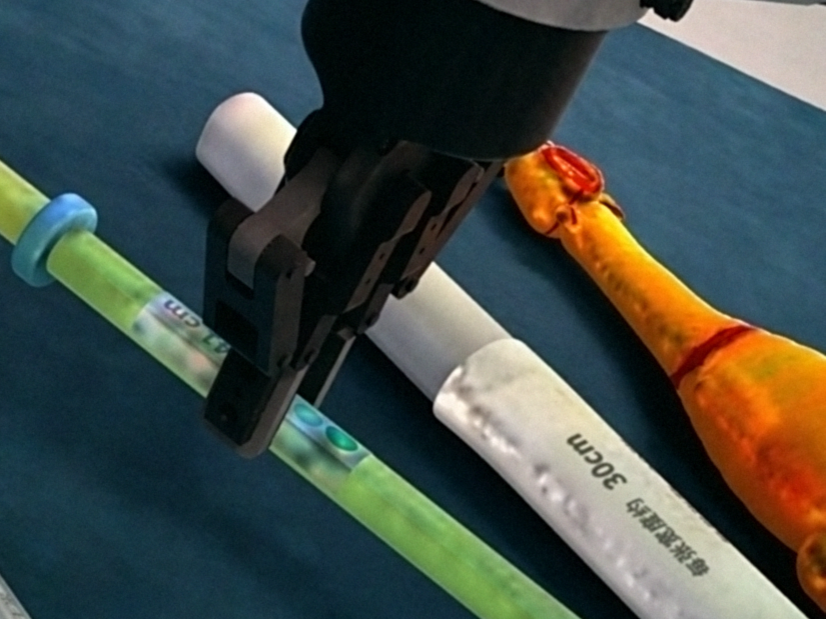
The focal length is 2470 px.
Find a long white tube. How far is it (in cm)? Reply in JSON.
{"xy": [546, 414], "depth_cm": 85.8}
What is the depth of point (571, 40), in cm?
62.4
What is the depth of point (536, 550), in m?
0.853
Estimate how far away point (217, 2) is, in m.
1.089
